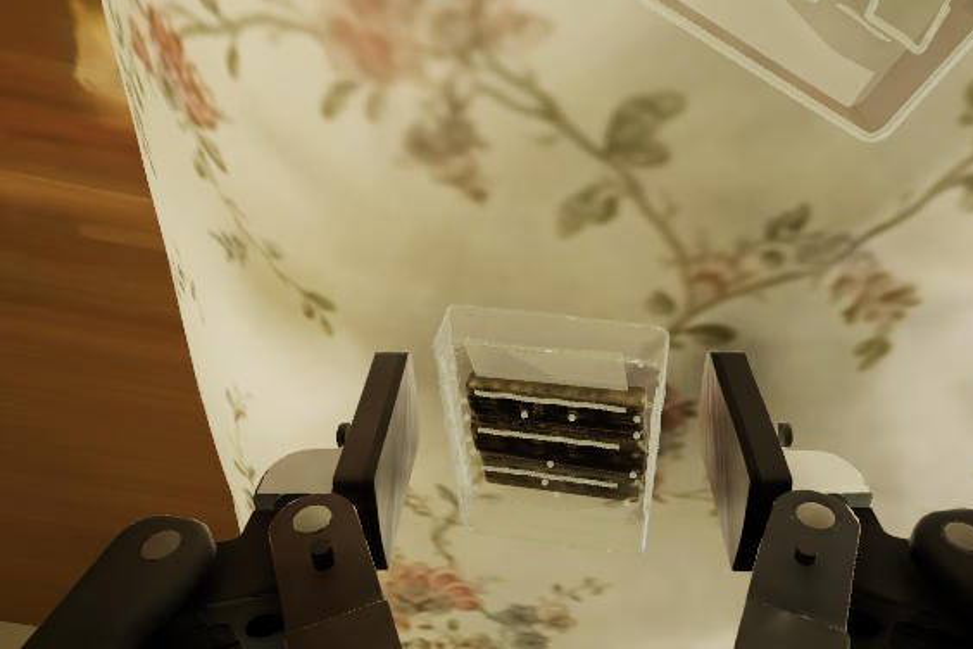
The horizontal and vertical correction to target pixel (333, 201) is 0.043 m left and 0.035 m up.
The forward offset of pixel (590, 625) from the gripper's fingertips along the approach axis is 0.026 m.
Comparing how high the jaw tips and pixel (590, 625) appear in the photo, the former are higher.
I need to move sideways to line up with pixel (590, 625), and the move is 0.011 m right.
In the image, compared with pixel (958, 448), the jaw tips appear higher.
